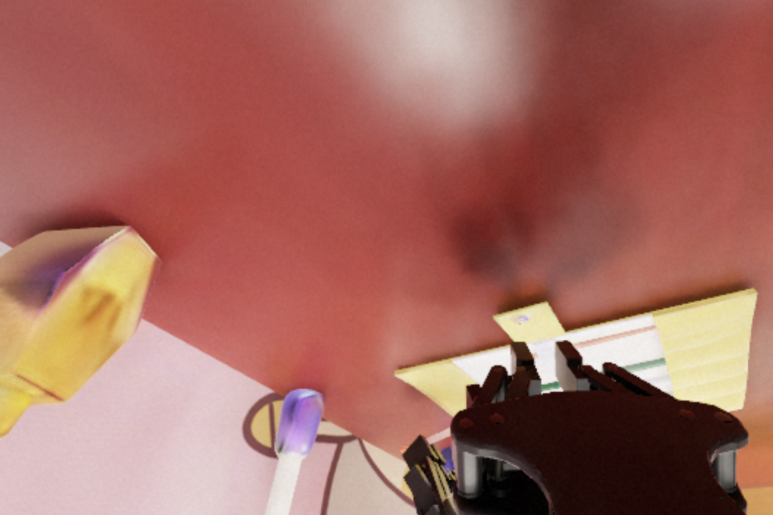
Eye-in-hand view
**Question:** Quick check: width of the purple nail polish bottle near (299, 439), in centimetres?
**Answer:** I'd estimate 2.8 centimetres.

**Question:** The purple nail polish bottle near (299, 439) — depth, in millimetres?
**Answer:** It's 267 millimetres away.

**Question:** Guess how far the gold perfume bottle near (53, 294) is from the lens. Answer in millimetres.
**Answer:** Roughly 136 millimetres from the viewpoint.

